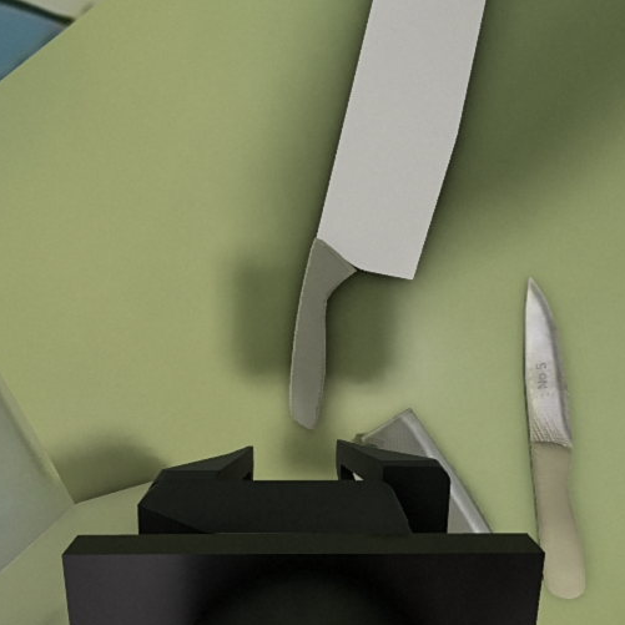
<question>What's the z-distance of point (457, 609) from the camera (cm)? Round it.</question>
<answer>8cm</answer>
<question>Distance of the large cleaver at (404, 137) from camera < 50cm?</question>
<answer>yep</answer>
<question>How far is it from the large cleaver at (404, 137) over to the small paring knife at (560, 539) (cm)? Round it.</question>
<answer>28cm</answer>
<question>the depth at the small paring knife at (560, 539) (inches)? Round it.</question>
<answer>10in</answer>
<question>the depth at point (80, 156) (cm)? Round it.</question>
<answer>25cm</answer>
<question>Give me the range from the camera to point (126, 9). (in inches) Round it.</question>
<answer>9in</answer>
